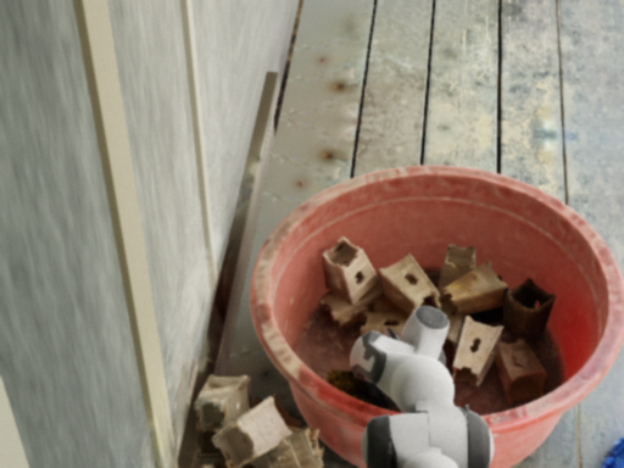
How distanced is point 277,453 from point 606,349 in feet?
2.214

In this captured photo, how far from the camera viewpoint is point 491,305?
2731 millimetres

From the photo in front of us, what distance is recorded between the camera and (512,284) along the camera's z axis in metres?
2.825

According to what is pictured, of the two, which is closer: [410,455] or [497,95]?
[410,455]

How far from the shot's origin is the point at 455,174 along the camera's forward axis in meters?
2.703

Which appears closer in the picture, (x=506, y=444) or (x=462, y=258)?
(x=506, y=444)

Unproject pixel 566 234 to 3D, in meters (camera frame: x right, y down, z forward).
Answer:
(0.555, 0.001, 2.624)

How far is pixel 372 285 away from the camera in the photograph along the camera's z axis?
108.26 inches

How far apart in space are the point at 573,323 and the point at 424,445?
808 millimetres

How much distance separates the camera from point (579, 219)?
259.9 cm

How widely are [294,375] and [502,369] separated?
1.833 feet

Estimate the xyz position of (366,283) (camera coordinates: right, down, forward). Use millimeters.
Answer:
(123, 112, 2730)

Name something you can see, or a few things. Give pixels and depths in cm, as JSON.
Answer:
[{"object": "tan hollow wooden block", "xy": [474, 371], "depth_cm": 261.4}]

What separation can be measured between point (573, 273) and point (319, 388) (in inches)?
27.17

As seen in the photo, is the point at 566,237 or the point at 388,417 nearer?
the point at 388,417

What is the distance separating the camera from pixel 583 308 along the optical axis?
8.527ft

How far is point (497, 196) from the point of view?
2.711m

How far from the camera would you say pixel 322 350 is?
8.970ft
